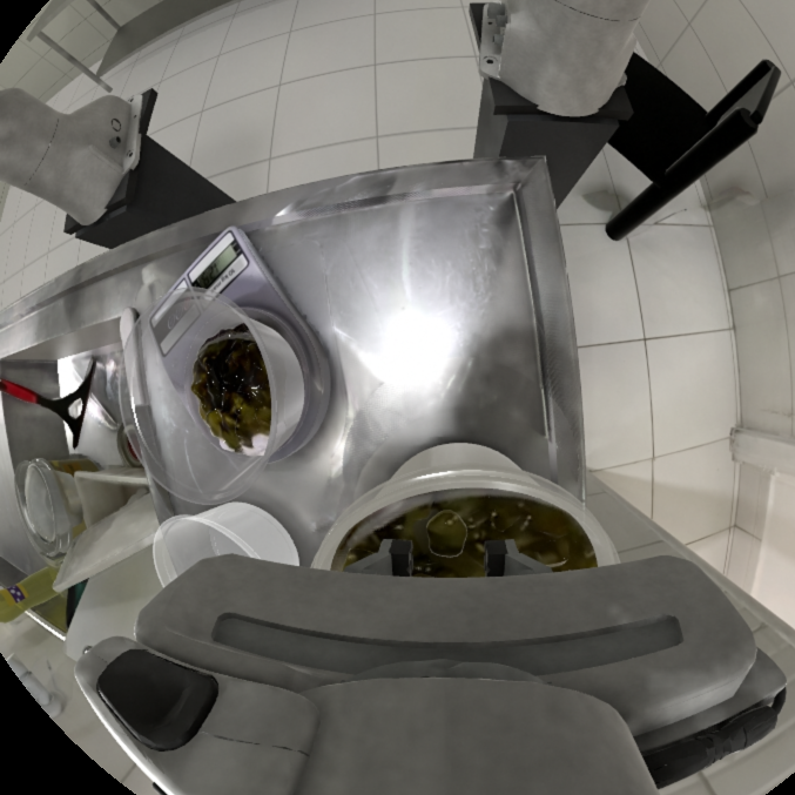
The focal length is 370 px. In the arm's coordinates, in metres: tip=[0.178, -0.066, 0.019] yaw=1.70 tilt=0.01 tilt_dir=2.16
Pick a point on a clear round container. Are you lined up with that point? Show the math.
Clear round container: at (145, 385)
Where the gripper would land: (448, 533)
Offset right in the picture ≈ -0.254 m
Offset up in the picture ≈ 0.075 m
Picture right, in the arm's axes = (cos(yaw), sin(yaw)) = (cos(1.70), sin(1.70)) = (-0.129, 0.992)
Picture up, in the arm's axes = (-sin(yaw), cos(yaw)) = (-0.992, -0.129)
Move = offset right × picture right + offset up × picture up = -0.254 × (-0.129, 0.992) + 0.075 × (-0.992, -0.129) = (-0.042, -0.262) m
New position = tip + move = (0.178, -0.066) + (-0.042, -0.262) = (0.136, -0.328) m
Length of the move = √((-0.042)² + (-0.262)²) = 0.265 m
Lined up (within 0.02 m)? 0.265 ≥ 0.02, so no
